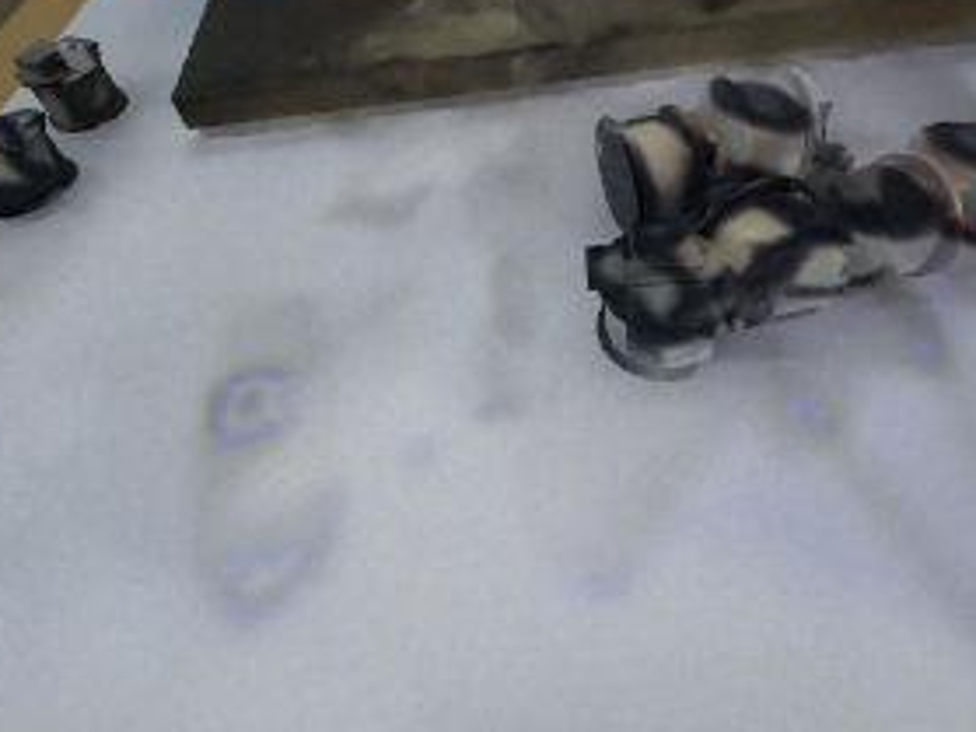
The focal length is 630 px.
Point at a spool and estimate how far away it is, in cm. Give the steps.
Position in the image: (907, 211)
Edge pixels: (884, 154), (918, 276)
Size in pixels = sqrt((918 - 884)**2 + (276 - 154)**2) = 127 px
Physical size ~ 3.2 cm
Depth = focal length * physical size / size in pixels = 630 * 3.2 / 127 = 15.9 cm
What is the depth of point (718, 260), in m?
0.151
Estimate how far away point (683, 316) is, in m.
0.143
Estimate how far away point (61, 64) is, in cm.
24.9
